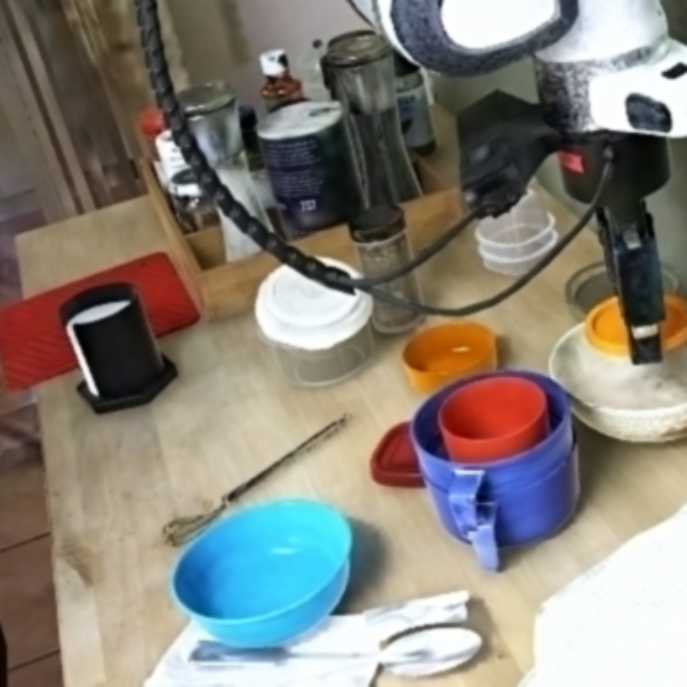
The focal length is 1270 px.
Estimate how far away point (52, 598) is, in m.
2.30
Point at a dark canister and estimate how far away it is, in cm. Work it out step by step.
Pixel: (330, 195)
Edge pixels: (295, 103), (328, 228)
Size in the image = sqrt((328 - 295)**2 + (228 - 103)**2) = 129 px
Actual size ~ 12.8 cm
Depth = focal length * actual size / size in the image = 1270 * 12.8 / 129 = 126.0 cm
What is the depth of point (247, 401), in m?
1.05
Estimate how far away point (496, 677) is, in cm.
73.8
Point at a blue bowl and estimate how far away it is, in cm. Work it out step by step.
Pixel: (297, 555)
Edge pixels: (188, 613), (352, 531)
Size in the image = sqrt((352 - 188)**2 + (613 - 531)**2) = 183 px
Actual size ~ 11.4 cm
Depth = focal length * actual size / size in the image = 1270 * 11.4 / 183 = 79.1 cm
